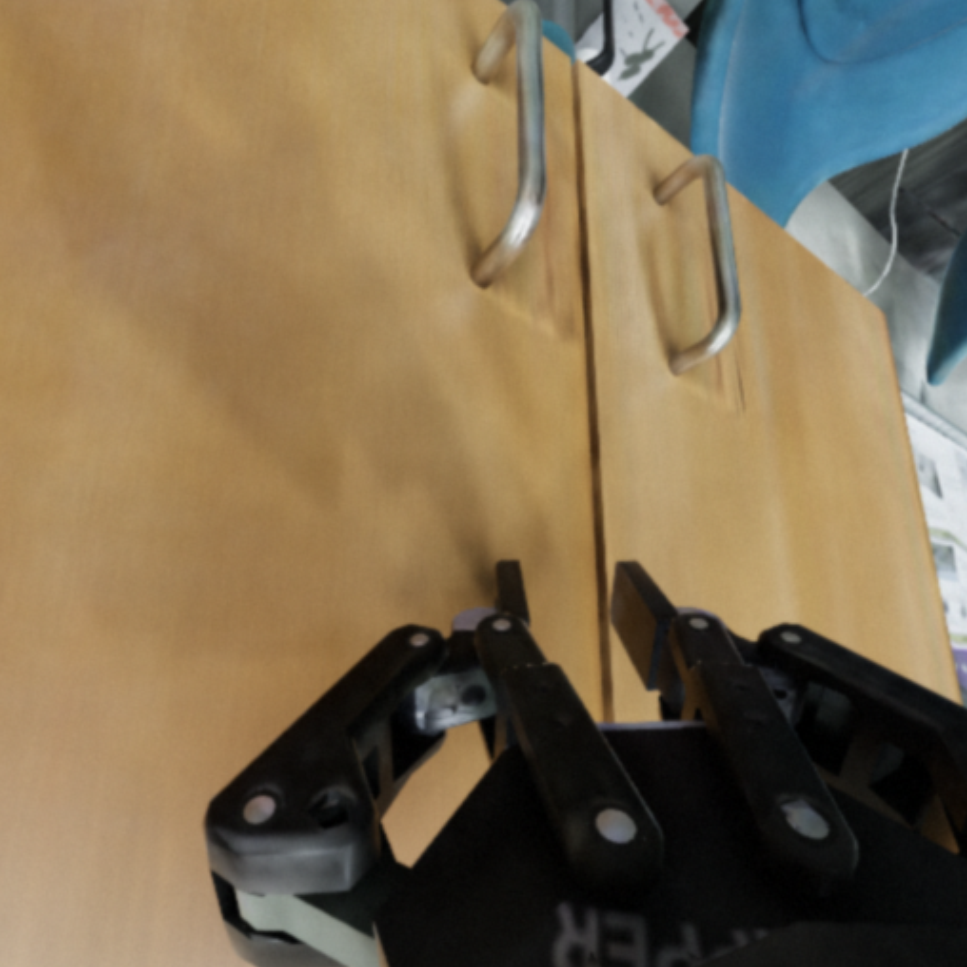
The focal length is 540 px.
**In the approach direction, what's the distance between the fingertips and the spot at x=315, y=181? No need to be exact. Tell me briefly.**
Approx. 5 cm.

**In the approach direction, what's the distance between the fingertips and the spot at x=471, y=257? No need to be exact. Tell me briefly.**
Approx. 7 cm.

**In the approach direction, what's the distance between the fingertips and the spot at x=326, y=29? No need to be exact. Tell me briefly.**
Approx. 8 cm.

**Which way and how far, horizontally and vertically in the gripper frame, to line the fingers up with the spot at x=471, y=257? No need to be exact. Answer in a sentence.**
You'd move 3 cm left and 10 cm up.

